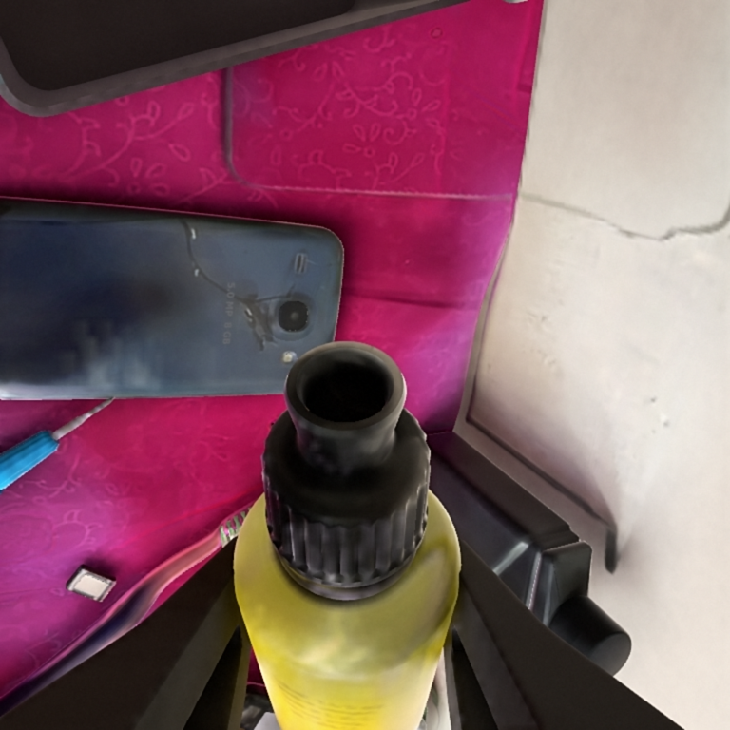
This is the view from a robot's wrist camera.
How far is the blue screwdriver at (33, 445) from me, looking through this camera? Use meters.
0.218 m
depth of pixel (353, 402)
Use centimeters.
7.2 cm
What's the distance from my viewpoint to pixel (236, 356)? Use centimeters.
24.0 cm
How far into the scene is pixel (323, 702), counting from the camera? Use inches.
3.8 in
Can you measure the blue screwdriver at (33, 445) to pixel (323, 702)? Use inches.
6.4 in
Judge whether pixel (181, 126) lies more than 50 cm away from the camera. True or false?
false
